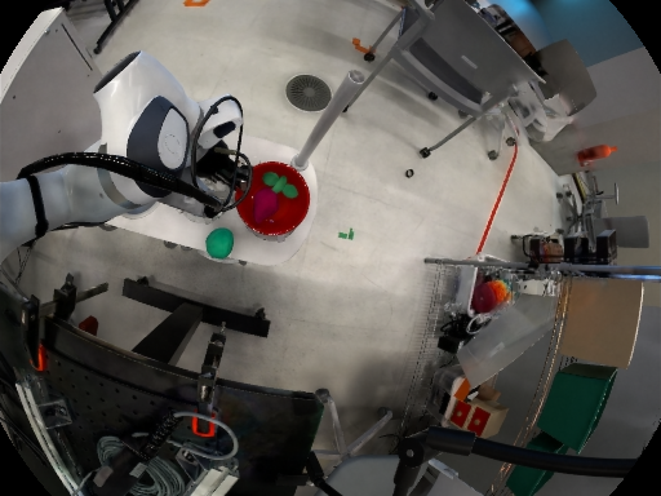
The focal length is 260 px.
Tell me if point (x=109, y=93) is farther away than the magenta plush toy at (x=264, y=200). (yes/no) no
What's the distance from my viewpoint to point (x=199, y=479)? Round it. That's 0.20 m.
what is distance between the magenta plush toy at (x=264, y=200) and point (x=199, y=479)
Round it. Roughly 0.50 m in a straight line.
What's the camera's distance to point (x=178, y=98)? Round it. 0.23 m from the camera.
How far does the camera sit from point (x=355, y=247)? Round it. 1.14 m.
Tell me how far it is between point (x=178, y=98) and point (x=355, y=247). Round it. That's roughly 0.97 m.
